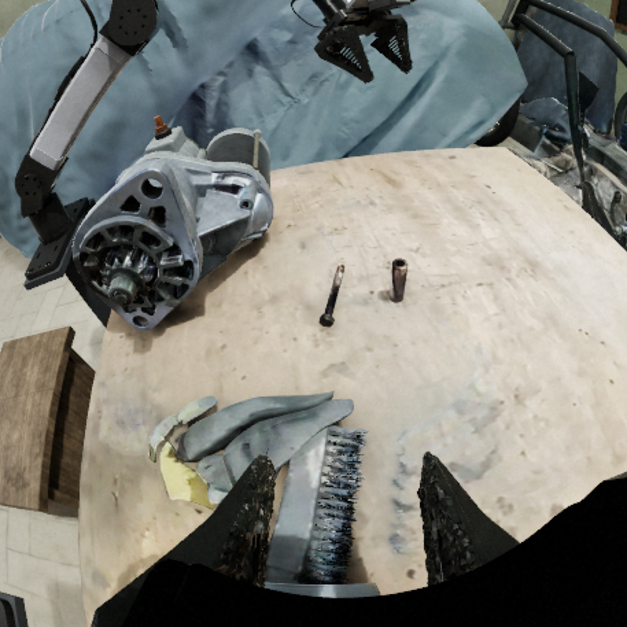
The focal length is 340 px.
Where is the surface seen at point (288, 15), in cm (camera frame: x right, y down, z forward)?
(-8.9, -80.9, 67.0)

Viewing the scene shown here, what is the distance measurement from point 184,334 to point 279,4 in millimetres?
927

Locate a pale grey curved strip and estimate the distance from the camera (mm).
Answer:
[184,413], 243 mm

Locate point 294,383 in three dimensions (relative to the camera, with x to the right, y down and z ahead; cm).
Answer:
(-1.5, 5.4, 25.8)

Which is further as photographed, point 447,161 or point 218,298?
point 447,161

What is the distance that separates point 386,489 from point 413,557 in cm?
5.1

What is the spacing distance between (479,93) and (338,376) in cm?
110.4

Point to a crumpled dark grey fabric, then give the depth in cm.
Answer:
[301, 420], 20.7 cm

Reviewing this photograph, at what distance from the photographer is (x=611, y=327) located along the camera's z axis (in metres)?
0.244

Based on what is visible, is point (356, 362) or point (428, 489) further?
point (356, 362)

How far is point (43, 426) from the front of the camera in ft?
1.544

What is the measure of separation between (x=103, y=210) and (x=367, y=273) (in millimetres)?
239

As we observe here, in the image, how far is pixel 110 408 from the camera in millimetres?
255

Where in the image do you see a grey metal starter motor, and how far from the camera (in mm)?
(183, 191), 269 mm

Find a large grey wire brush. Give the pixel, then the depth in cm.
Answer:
(309, 468), 19.0 cm

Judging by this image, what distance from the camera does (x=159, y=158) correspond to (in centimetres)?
28.3

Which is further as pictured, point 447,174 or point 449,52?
point 449,52

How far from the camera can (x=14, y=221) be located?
958 mm

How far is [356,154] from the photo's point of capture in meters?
0.960

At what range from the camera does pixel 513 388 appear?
0.229 m

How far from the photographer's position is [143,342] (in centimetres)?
29.8
